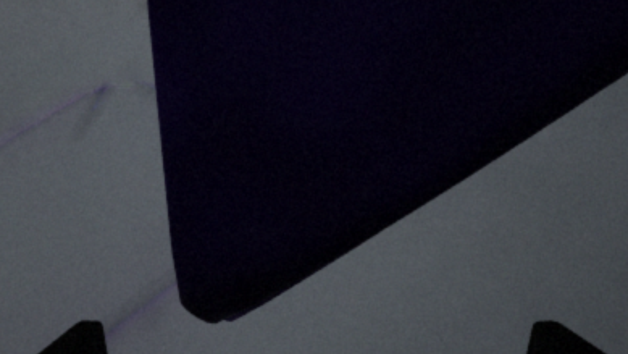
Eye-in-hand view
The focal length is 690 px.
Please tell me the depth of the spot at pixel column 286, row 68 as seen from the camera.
6.5 centimetres.

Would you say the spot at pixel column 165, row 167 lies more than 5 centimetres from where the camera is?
Yes.

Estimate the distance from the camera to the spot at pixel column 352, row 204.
7.8 centimetres.

